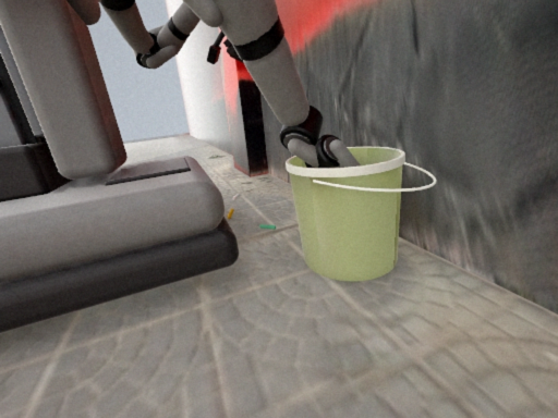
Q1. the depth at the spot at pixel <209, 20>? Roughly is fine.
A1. 28cm, roughly.

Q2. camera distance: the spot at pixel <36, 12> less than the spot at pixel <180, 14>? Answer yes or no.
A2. Yes.

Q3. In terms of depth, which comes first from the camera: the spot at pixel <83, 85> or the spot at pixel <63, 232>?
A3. Closer: the spot at pixel <63, 232>

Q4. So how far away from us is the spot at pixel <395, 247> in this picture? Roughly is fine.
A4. Approximately 45cm.

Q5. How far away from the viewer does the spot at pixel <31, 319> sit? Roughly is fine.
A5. Its depth is about 37cm.

